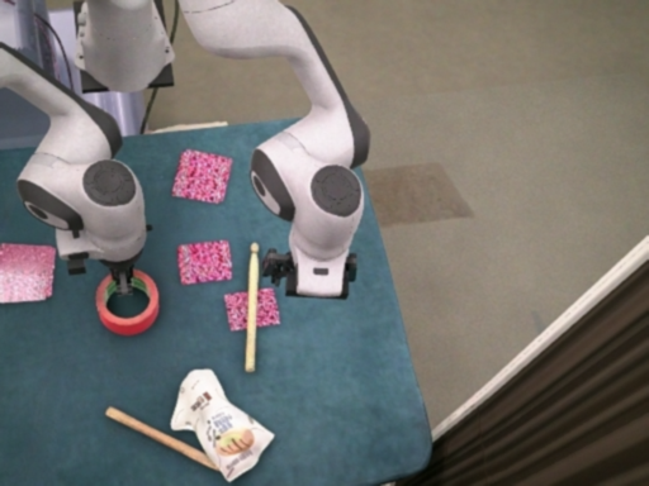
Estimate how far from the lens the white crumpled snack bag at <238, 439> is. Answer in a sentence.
The white crumpled snack bag at <238, 439> sits 1.49 metres from the camera.

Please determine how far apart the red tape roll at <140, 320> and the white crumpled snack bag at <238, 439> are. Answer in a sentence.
The red tape roll at <140, 320> and the white crumpled snack bag at <238, 439> are 0.25 metres apart.

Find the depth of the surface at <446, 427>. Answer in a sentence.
Seen from the camera, the surface at <446, 427> lies at a depth of 1.67 metres.

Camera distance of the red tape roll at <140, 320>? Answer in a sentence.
From where the picture was taken, the red tape roll at <140, 320> is about 1.53 metres away.

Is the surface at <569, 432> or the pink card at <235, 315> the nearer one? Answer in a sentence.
Depth-wise, of the surface at <569, 432> and the pink card at <235, 315>, the nearer is the surface at <569, 432>.

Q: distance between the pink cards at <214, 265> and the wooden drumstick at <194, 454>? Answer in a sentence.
The distance from the pink cards at <214, 265> to the wooden drumstick at <194, 454> is 0.34 metres.

